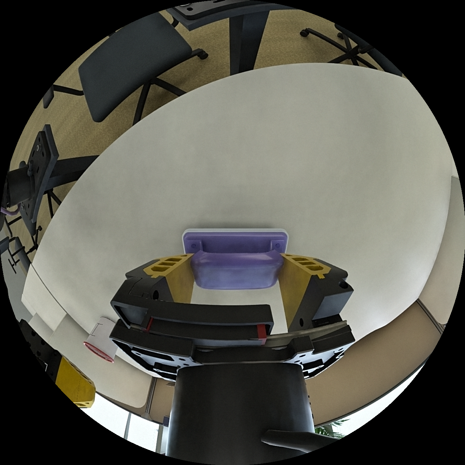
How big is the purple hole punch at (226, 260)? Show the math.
Real size ≈ 6.9 cm
Endpoints: (190, 260), (283, 260)
Apparent size = 283 - 190 = 93 px
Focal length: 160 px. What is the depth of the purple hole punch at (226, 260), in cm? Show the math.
Distance = focal length × real size / apparent size = 160 × 6.9 / 93 = 11.9 cm
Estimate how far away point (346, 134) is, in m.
0.131
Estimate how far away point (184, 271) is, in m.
0.108
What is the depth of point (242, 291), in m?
0.224
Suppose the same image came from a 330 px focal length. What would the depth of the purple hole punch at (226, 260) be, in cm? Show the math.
Distance = focal length × real size / apparent size = 330 × 6.9 / 93 = 24.5 cm
